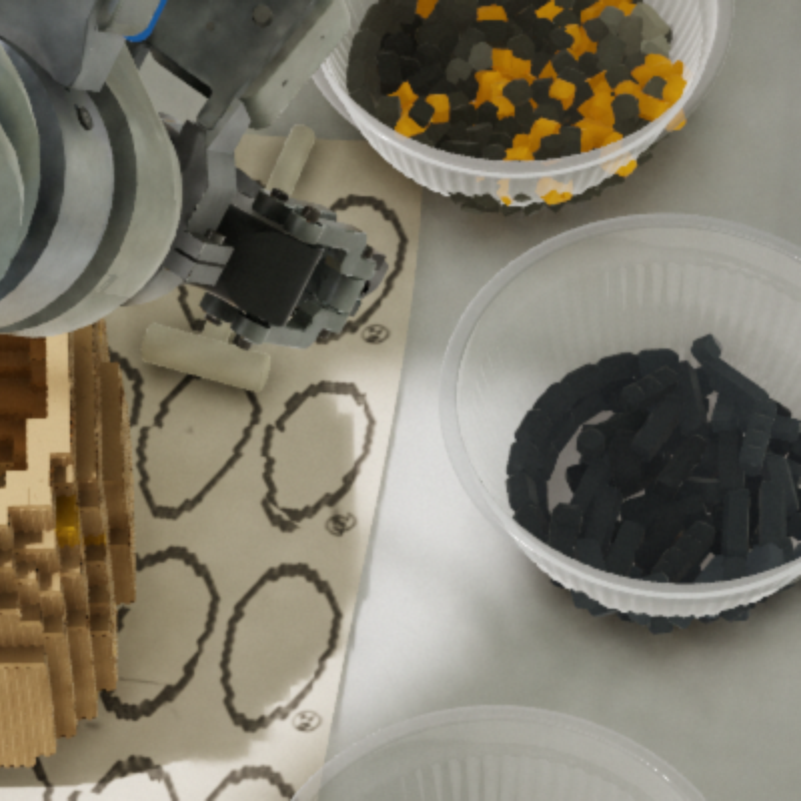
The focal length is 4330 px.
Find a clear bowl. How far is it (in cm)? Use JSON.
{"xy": [493, 379], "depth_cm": 139.2}
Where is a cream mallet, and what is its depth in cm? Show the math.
Pixel: (199, 359)
Edges: (146, 331), (269, 365)
Apparent size = √((269 − 146)² + (365 − 331)²) = 128 px
Real size ≈ 4.3 cm
Distance = focal length × real size ÷ apparent size = 4330 × 4.3 ÷ 128 = 145.5 cm
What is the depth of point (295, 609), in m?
1.380
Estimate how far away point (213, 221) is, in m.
1.147
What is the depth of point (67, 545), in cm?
128.0
